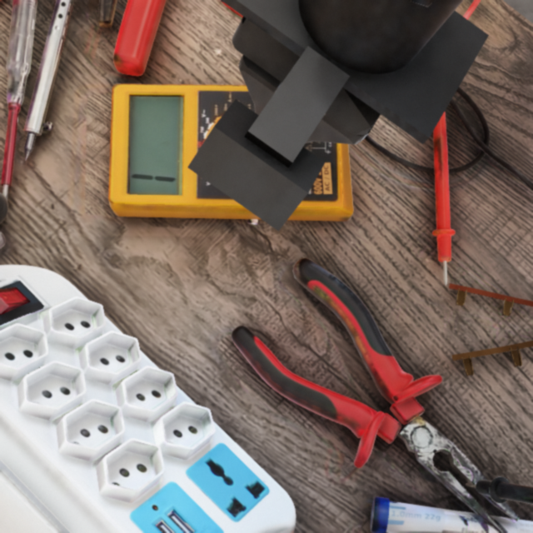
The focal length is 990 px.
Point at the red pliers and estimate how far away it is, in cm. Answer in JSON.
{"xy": [351, 314], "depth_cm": 49.8}
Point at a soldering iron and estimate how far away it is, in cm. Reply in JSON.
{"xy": [52, 53], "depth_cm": 54.8}
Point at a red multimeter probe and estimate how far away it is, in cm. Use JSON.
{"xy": [440, 138], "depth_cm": 53.3}
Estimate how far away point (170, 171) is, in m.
0.522
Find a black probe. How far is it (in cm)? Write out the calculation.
Position in the image: (503, 494)
Edges: (498, 502), (500, 477)
Apparent span = √((500 − 498)² + (502 − 477)²) = 25 px
True span ≈ 1.2 cm
Distance = focal length × true span / apparent span = 990 × 1.2 / 25 = 47.5 cm
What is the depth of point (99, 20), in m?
0.558
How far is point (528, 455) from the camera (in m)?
0.498
